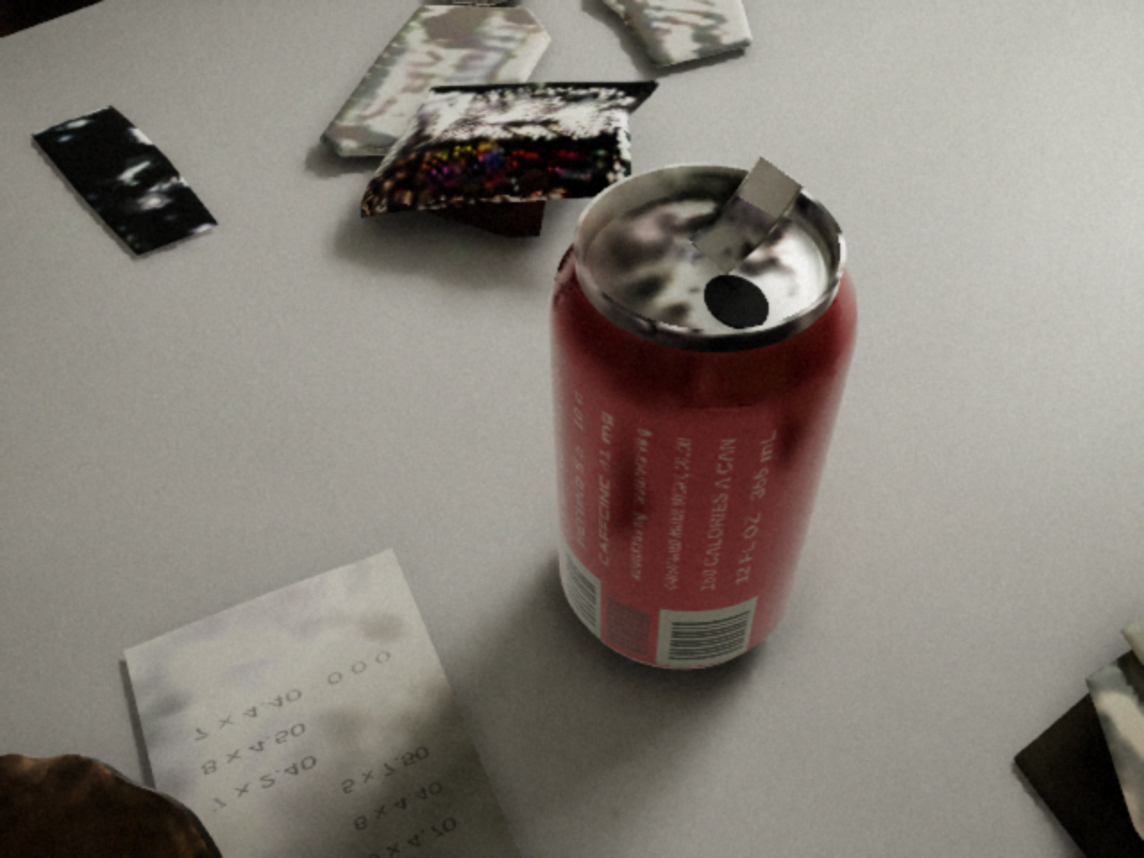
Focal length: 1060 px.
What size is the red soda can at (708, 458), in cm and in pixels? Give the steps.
Physical span ≈ 12.5 cm
Edge pixels: (695, 162), (718, 662)
Span in pixels = √((718 - 695)² + (662 - 162)²) = 501 px
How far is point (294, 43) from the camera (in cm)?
51.4
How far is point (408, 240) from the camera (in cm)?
41.2
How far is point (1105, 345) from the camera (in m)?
0.366
